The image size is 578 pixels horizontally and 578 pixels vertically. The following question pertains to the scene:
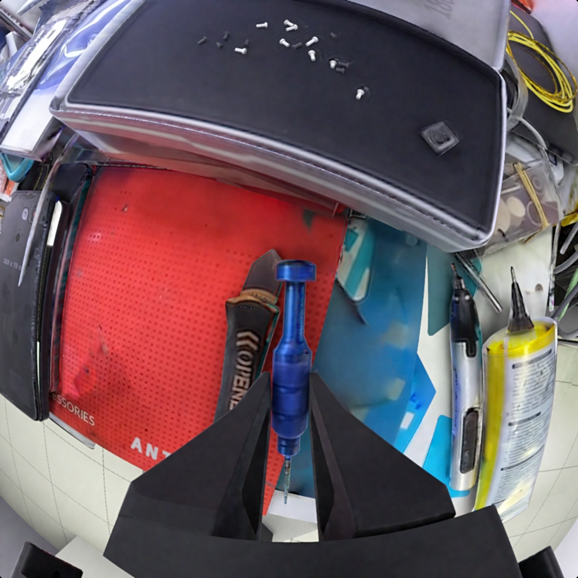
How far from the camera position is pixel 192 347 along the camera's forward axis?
0.463 feet

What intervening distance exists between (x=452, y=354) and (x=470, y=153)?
0.315 feet

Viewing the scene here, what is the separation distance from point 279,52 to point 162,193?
0.335ft

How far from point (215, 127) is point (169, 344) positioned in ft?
0.366

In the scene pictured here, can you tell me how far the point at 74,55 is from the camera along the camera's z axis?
0.277ft

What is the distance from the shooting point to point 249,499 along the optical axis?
0.076m

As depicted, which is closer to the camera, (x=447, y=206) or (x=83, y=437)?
(x=447, y=206)

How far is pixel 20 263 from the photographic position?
0.131 metres

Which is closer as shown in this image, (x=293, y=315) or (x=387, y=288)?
(x=293, y=315)

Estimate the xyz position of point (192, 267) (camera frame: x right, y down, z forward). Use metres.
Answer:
(-0.051, -0.011, 0.143)

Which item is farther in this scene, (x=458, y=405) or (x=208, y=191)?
(x=208, y=191)

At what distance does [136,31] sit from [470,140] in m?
0.164

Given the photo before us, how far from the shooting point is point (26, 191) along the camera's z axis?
0.132 m

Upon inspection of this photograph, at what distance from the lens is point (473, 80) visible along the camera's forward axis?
8.3 cm

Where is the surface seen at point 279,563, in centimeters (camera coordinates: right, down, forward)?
(-0.1, 4.1, 2.8)

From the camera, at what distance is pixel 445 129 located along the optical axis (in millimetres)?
81

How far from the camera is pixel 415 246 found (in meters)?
0.137
